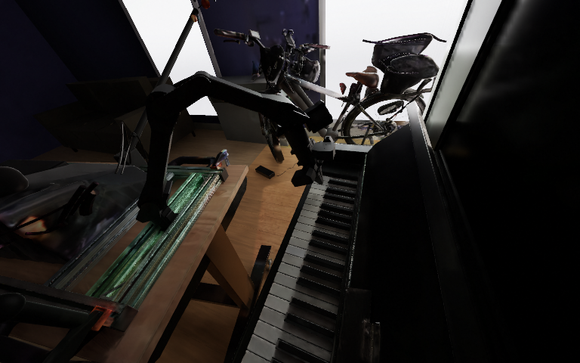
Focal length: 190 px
which one closer to camera, the bicycle at [402, 67] or the black piano key lid at [394, 265]? Use a full sentence.
Of the bicycle at [402, 67] and the black piano key lid at [394, 265], the camera is closer to the black piano key lid.
Compared with point [253, 190], is the white piano key at [288, 269] farther from the camera? Write 1 for yes and 0 for no.
0
Find the difference in distance from the camera, point [319, 185] versus point [522, 215]. Report lengths in centimeters. No need to be exact. Use a full sentence.
Subtracting the depth of point [522, 215] from that of point [319, 185] gives 42 centimetres.
Identify the one closer to the camera: point [551, 286] or point [179, 261]. Use a full sentence.
In this photo, of point [551, 286] and point [179, 261], the one closer to the camera is point [551, 286].
Can you measure point [21, 175] to the black piano key lid at [394, 265], in centimeters? No need to be exact. Use a full sentence.
The distance of point [21, 175] from the black piano key lid at [394, 265] is about 81 centimetres.
What's the depth of point [122, 277] in this frame, in centimeters? No need to be exact. Use a full sentence.
From the look of it, point [122, 277] is 46 centimetres from the camera.
What is the distance between the camera and point [21, 175], in centimeters? No need to be exact. Use a full sentence.
Seen from the camera, point [21, 175] lies at a depth of 44 centimetres.
